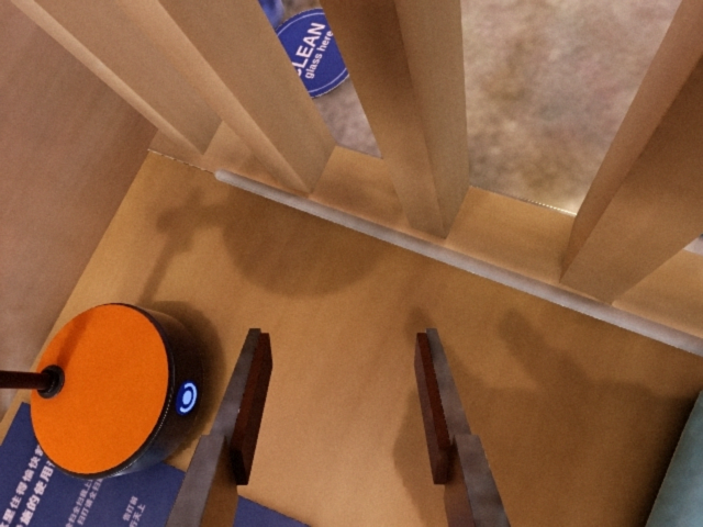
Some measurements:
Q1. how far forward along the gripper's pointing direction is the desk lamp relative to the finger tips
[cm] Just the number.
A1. 7.9

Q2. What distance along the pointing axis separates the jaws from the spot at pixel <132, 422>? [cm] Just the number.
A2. 6.3

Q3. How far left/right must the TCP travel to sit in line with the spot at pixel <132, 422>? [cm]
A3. 12.5 left

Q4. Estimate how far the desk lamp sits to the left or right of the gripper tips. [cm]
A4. 13.3 left

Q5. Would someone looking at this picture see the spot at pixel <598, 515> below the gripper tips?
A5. yes

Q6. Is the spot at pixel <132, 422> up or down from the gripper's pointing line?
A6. down

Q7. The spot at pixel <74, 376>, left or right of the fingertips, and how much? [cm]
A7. 17.0 left

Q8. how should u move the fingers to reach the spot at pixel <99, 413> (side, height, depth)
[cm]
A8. 14.8 left, 11.2 down, 7.1 forward

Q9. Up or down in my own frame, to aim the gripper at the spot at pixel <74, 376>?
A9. down

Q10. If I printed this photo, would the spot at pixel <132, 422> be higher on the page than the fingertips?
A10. no

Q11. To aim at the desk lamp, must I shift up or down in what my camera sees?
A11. down

